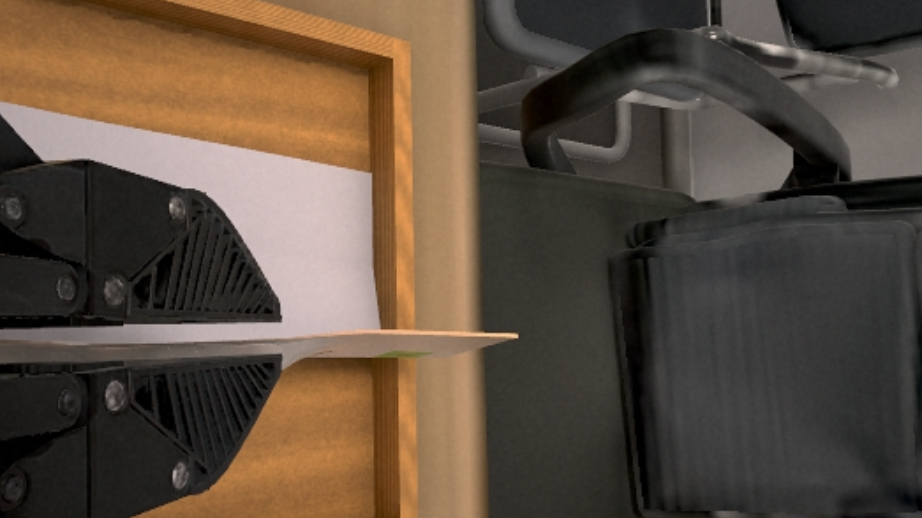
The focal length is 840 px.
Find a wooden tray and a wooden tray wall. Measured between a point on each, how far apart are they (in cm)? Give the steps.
Wooden tray: pixel (293, 110), depth ≈ 30.4 cm
Wooden tray wall: pixel (392, 125), depth ≈ 31.4 cm
Gap across the image ≈ 3.4 cm
Depth gap = 31.4 − 30.4 = 1.0 cm
Distance = √(gap across the image² + depth gap²) = √(3.4² + 1.0²) = 3.5 cm
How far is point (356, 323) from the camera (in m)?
0.311
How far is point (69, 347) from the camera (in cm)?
17.7
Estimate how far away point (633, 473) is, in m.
0.960
